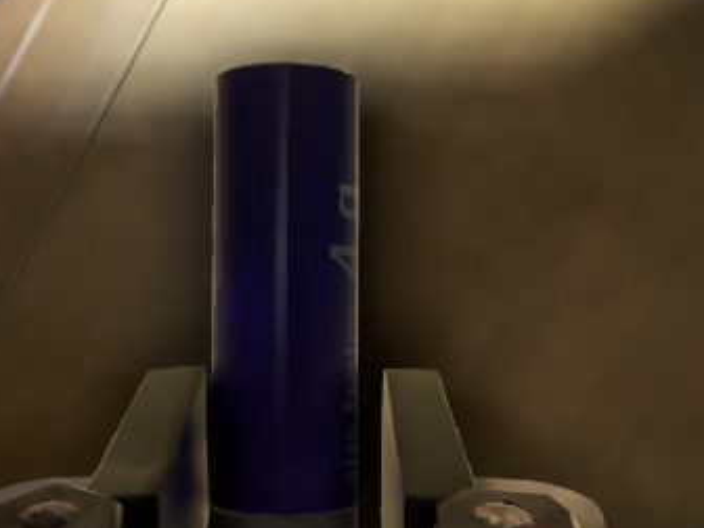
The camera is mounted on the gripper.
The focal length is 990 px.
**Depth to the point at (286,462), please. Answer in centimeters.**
approximately 11.2 cm

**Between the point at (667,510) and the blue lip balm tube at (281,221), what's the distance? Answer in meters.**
approximately 0.064 m

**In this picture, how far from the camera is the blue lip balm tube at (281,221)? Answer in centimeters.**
approximately 11.3 cm

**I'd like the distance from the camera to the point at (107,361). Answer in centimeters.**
approximately 13.0 cm

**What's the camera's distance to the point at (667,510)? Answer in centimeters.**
approximately 13.1 cm

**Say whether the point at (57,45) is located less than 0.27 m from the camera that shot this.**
yes

